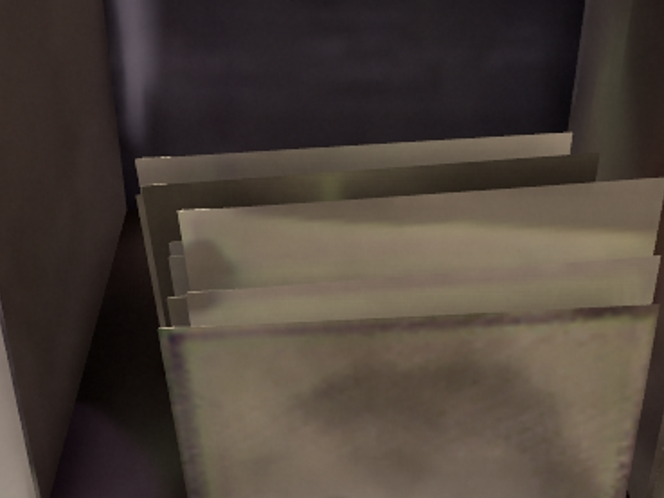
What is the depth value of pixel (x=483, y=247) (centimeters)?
7.8 centimeters
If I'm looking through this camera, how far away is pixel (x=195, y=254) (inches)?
3.1 inches
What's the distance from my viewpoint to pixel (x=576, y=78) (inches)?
7.3 inches
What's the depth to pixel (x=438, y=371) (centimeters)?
7.8 centimeters
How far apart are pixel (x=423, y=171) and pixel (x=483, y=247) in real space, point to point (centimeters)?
0.7 centimeters
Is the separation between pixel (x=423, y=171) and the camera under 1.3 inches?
No
